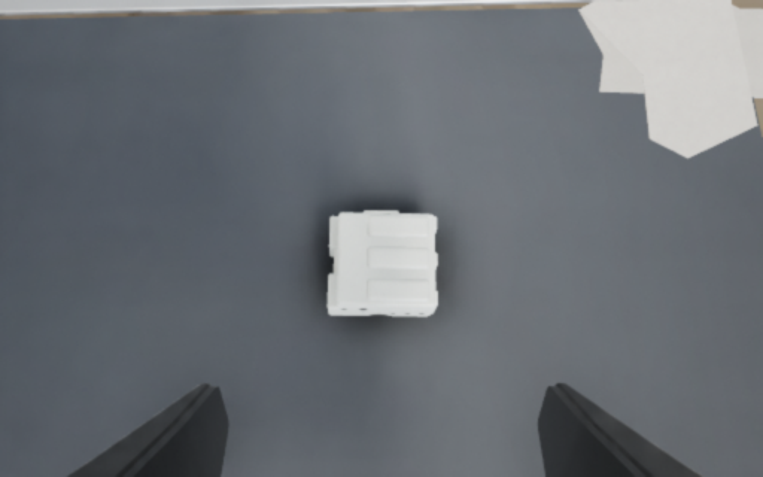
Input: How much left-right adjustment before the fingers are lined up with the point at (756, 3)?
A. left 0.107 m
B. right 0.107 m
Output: B
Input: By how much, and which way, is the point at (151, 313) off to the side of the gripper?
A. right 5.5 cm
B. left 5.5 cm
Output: B
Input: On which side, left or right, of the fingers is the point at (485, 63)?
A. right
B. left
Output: A
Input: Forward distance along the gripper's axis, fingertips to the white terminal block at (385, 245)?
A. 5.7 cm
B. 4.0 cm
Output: A
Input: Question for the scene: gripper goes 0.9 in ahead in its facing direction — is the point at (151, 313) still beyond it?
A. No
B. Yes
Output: B
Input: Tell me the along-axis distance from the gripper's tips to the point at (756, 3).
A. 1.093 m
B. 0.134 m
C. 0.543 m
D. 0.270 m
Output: B
